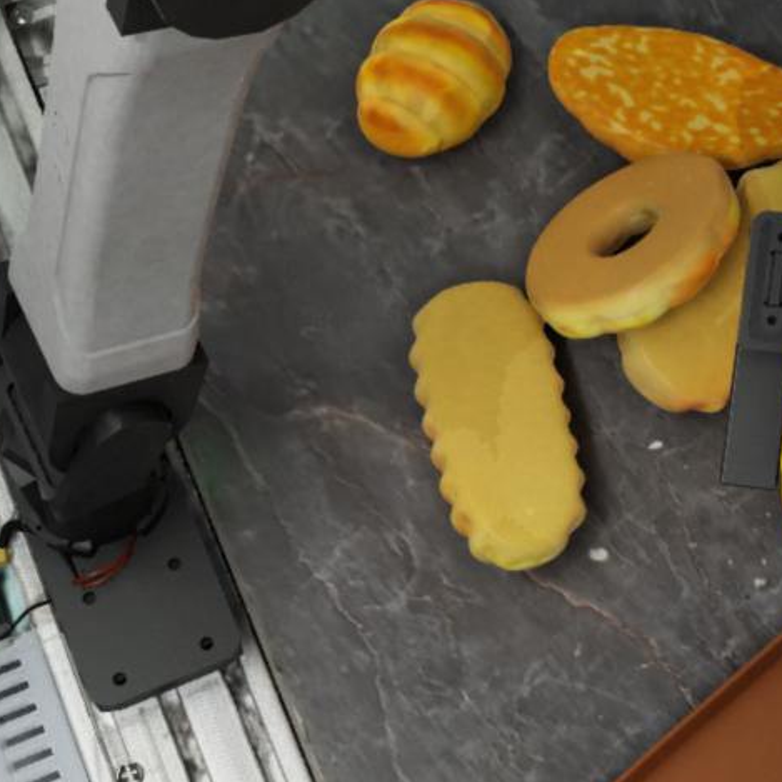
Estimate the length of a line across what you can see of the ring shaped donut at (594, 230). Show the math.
Real span ≈ 10.2 cm
Opposite edges: (535, 308), (731, 183)
Span in pixels = √((731 − 535)² + (308 − 183)²) = 232 px
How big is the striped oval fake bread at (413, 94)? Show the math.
Real span ≈ 8.6 cm
Opposite edges: (369, 139), (493, 15)
Span in pixels = √((493 − 369)² + (139 − 15)²) = 175 px
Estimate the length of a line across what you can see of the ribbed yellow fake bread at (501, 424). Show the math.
Real span ≈ 6.2 cm
Opposite edges: (433, 441), (568, 409)
Span in pixels = √((568 − 433)² + (441 − 409)²) = 139 px
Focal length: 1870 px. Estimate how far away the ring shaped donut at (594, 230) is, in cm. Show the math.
Distance = focal length × real span ÷ span in pixels = 1870 × 10.2 ÷ 232 = 82.2 cm
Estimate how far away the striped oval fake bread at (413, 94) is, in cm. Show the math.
Distance = focal length × real span ÷ span in pixels = 1870 × 8.6 ÷ 175 = 91.9 cm
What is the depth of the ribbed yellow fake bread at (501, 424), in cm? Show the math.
Distance = focal length × real span ÷ span in pixels = 1870 × 6.2 ÷ 139 = 83.4 cm
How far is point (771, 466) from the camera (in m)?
0.692
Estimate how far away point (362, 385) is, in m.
0.871
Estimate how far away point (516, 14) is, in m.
0.944
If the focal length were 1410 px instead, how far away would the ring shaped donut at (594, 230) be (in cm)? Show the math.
Distance = focal length × real span ÷ span in pixels = 1410 × 10.2 ÷ 232 = 62.0 cm
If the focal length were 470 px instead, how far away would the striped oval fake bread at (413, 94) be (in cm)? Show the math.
Distance = focal length × real span ÷ span in pixels = 470 × 8.6 ÷ 175 = 23.1 cm
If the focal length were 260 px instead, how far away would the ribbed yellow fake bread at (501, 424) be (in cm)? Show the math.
Distance = focal length × real span ÷ span in pixels = 260 × 6.2 ÷ 139 = 11.6 cm
